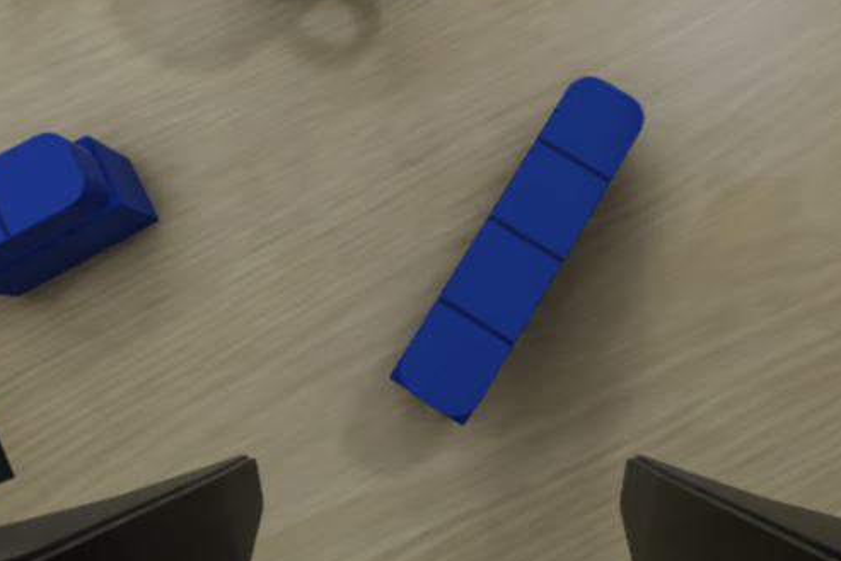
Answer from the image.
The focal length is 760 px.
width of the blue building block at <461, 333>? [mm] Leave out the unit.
29

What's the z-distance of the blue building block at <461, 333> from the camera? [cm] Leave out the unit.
24.6

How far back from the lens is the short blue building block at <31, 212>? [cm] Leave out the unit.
25.4

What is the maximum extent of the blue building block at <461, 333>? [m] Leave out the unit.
0.123

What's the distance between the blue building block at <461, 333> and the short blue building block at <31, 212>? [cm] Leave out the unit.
14.9

